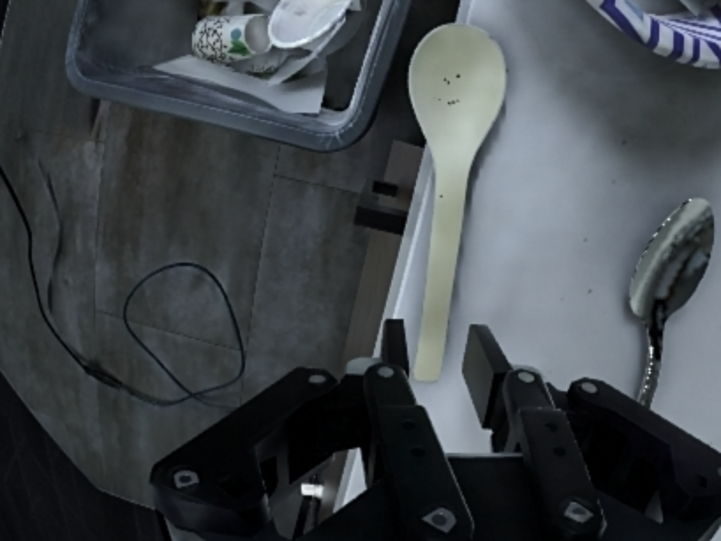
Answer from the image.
Operator: hmm, the spoon at (x=464, y=96)... left of my hand or right?
Robot: right
Operator: What's the vertical misalignment between the gripper heading and the metal spoon at (x=686, y=265), seen in the wrist cam? Report lengths in inches.
Robot: up by 1.0
Operator: Please find the distance between the spot at (x=383, y=60) and the gripper's fingertips. Report lengths in inches.
Robot: 14.6
